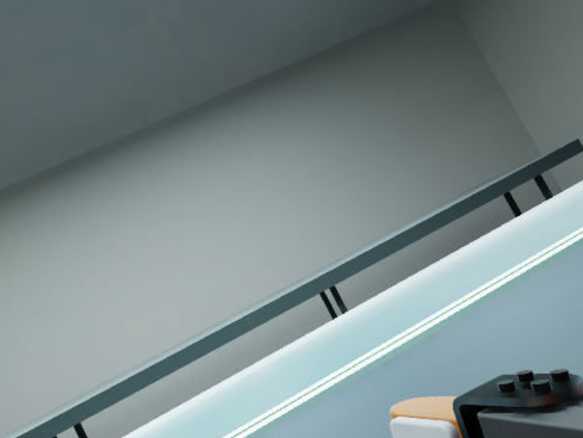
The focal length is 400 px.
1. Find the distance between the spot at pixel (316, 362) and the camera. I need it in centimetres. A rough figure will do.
56
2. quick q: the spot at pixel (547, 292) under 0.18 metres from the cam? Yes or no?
No
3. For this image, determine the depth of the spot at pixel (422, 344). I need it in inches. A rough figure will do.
17
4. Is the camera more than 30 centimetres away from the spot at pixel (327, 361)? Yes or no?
Yes
